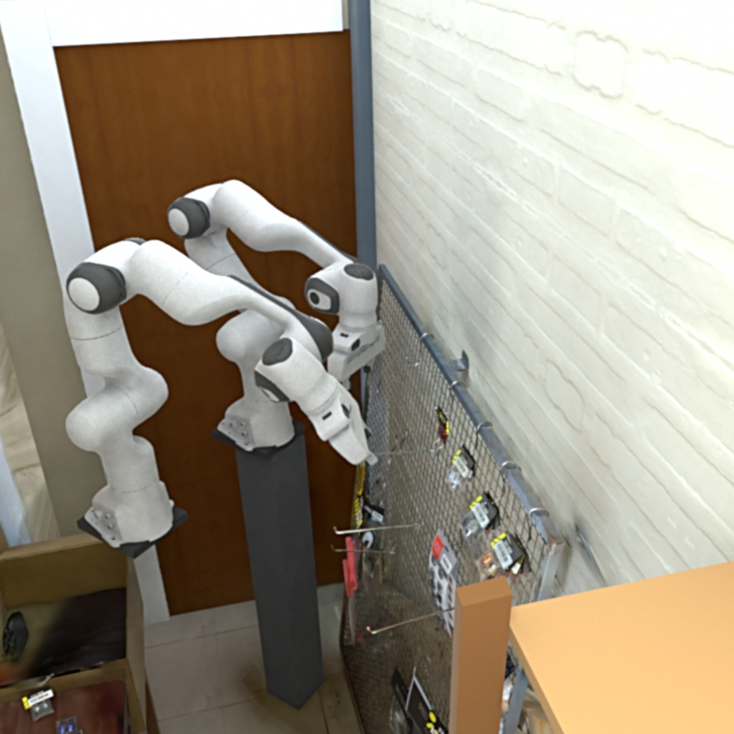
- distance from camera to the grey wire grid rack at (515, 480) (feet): 4.6
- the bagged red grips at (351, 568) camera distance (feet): 8.1
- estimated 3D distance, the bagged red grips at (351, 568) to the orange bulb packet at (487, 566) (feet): 3.8
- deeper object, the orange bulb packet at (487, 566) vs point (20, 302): point (20, 302)
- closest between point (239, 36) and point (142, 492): point (142, 492)
